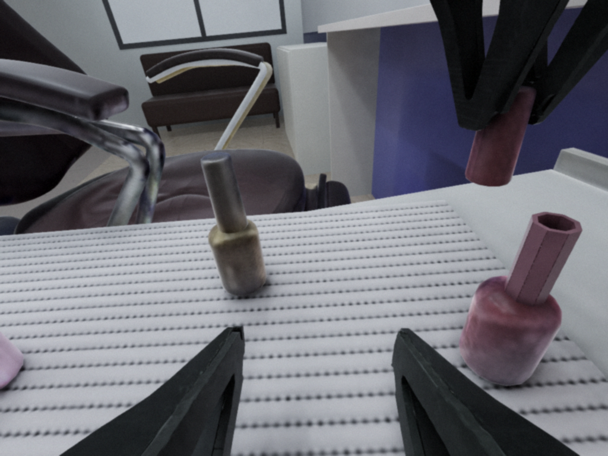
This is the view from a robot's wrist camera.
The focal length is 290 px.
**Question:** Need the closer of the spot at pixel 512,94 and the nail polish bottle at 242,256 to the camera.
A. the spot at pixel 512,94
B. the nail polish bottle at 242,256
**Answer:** A

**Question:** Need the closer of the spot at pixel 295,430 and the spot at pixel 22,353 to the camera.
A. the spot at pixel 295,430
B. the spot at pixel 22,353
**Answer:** A

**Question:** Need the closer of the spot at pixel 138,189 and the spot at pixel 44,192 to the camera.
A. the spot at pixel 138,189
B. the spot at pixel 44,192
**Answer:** A

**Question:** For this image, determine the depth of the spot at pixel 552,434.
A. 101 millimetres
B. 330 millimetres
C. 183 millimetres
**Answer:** A

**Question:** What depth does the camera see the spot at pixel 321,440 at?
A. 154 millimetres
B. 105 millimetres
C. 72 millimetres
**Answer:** B

